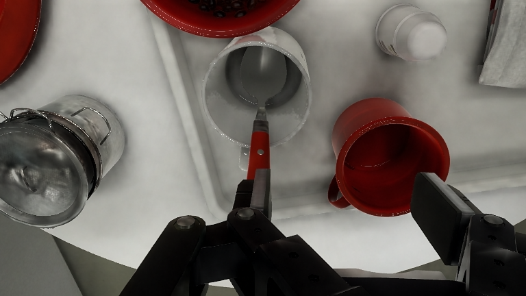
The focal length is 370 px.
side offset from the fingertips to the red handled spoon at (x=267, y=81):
left: 1.4 inches
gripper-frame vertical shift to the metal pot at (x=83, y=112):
down: 0.6 inches
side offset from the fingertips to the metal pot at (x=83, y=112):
left: 8.3 inches
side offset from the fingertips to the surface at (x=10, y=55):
left: 11.0 inches
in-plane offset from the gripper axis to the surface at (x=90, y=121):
left: 7.9 inches and down: 0.9 inches
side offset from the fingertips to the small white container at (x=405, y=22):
right: 2.7 inches
